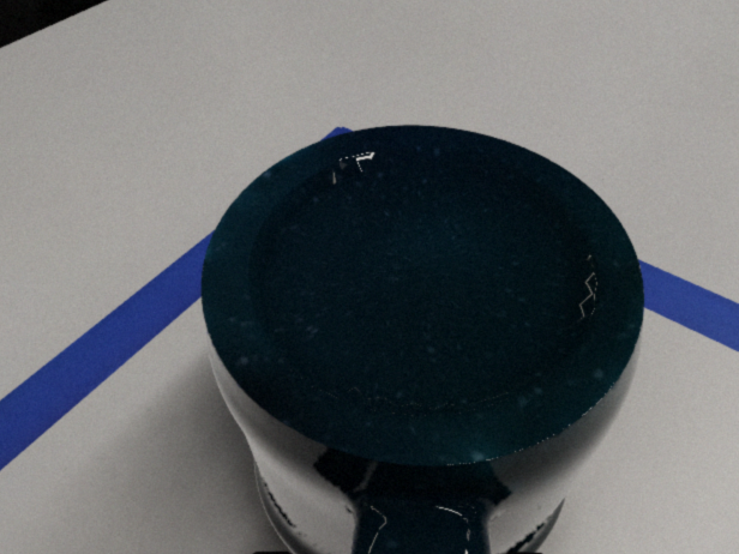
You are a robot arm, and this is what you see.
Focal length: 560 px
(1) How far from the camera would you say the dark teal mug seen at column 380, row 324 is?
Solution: 11.4 centimeters
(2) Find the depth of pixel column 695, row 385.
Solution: 19.9 centimeters
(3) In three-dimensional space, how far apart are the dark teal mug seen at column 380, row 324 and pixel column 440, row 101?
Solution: 23.4 centimeters
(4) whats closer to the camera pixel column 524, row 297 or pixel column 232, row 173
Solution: pixel column 524, row 297
